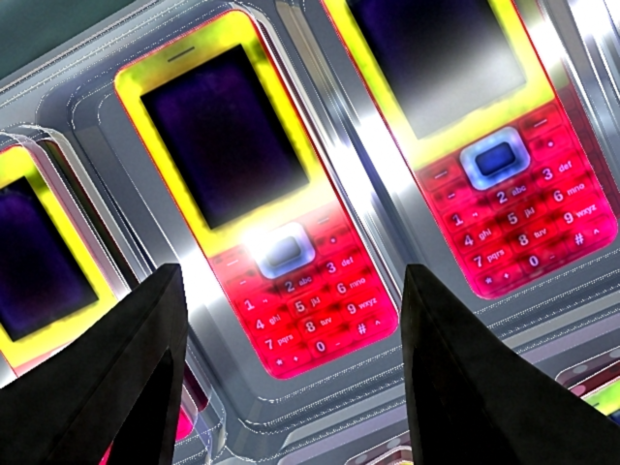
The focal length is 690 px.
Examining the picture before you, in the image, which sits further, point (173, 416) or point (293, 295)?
point (293, 295)

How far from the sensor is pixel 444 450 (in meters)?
0.10

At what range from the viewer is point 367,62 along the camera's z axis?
0.712ft

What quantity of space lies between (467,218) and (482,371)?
6.02 inches

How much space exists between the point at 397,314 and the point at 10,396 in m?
0.18

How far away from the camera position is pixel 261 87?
0.726 feet

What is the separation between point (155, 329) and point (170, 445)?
23mm

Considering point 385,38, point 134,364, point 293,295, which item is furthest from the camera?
point 293,295

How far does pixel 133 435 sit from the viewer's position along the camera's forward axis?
0.343 ft

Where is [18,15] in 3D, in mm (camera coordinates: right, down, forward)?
(-108, -80, 254)

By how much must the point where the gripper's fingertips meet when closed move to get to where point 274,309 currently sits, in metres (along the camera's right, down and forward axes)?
(-0.010, 0.017, 0.118)

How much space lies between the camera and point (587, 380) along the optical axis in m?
0.24

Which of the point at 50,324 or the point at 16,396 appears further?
the point at 50,324

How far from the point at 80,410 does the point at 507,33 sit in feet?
0.60

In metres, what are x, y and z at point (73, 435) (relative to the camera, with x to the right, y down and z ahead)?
(-0.024, 0.020, 0.069)

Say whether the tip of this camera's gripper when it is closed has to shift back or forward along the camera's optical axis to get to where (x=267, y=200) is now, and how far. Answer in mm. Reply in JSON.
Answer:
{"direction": "forward", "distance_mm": 109}

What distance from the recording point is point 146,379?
0.312ft

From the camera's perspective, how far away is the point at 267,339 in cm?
24.2

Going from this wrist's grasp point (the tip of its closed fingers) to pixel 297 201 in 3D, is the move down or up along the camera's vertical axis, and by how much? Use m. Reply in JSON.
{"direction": "up", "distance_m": 0.020}

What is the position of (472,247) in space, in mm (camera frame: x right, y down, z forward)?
(54, 5, 229)

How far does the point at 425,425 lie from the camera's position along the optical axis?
0.10 meters

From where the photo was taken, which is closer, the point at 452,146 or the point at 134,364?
the point at 134,364

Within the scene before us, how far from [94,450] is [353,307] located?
16.6 centimetres

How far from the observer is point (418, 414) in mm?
107

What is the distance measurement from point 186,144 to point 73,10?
7.4 centimetres

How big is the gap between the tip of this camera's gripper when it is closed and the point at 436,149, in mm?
116

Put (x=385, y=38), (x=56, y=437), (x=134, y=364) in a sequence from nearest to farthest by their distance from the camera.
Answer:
(x=56, y=437) → (x=134, y=364) → (x=385, y=38)
